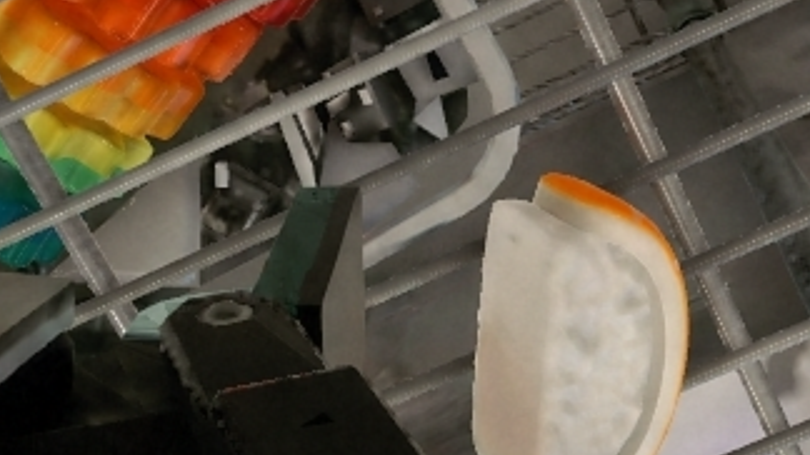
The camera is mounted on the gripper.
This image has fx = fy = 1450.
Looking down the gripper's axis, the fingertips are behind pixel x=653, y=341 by 6 cm.
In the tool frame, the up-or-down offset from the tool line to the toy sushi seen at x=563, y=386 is 4 cm down.
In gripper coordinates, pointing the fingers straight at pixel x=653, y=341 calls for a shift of 1 cm right and 4 cm down.
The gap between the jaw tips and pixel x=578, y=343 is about 7 cm.
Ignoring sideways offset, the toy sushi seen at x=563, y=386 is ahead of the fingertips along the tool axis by 5 cm.
